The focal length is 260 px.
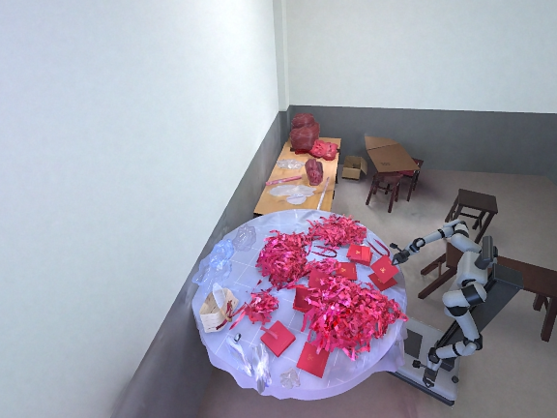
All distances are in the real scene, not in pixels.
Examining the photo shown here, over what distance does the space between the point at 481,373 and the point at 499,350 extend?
0.296 meters

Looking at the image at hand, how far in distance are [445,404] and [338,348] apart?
1195 mm

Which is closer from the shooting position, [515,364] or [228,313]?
[228,313]

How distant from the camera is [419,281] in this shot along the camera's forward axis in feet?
8.623

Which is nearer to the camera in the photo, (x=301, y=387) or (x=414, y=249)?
(x=301, y=387)

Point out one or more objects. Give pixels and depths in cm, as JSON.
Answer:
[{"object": "beige patterned bag", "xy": [209, 317], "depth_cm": 148.8}, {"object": "flat red square packaging", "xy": [306, 361], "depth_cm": 137.5}, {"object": "flat whitish plastic bag", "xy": [294, 198], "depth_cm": 302.2}]

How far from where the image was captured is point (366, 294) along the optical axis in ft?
5.089

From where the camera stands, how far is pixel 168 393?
1.548 metres

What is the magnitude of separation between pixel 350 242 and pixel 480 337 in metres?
0.947

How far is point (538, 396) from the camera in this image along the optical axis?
1798 millimetres

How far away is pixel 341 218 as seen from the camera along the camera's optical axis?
7.285 feet

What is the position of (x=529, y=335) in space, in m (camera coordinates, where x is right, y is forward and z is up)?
(2.219, 2.124, -1.123)

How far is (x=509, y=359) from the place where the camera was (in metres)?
1.999

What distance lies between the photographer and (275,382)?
1321 millimetres

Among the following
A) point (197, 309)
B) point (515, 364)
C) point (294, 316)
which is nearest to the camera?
point (294, 316)

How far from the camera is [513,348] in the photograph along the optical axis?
2055 mm

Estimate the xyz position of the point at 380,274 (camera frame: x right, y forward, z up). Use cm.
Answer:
(67.5, 165.9, -43.6)

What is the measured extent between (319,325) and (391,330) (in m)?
0.430
